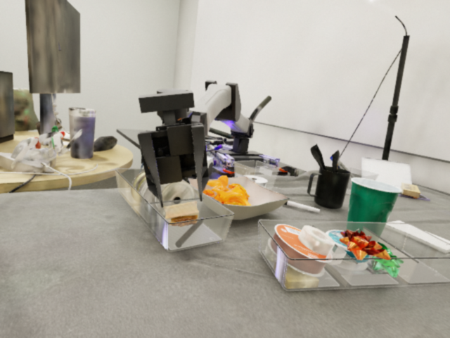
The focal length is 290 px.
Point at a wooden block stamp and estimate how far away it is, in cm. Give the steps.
Location: (188, 211)
Edge pixels: (165, 215), (197, 209)
Size in pixels = √((197 − 165)² + (215 − 209)²) = 33 px
Physical size ≈ 4.8 cm
Depth = focal length × physical size ÷ size in pixels = 290 × 4.8 ÷ 33 = 42.2 cm
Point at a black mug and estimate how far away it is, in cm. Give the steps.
Location: (337, 187)
Edge pixels: (308, 182), (346, 191)
Size in pixels = √((346 − 308)² + (191 − 182)²) = 39 px
Physical size ≈ 10.1 cm
Depth = focal length × physical size ÷ size in pixels = 290 × 10.1 ÷ 39 = 75.1 cm
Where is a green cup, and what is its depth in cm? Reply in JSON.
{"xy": [370, 197], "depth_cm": 57.4}
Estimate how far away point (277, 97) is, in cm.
200.5
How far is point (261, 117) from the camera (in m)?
2.150
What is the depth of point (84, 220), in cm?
54.1
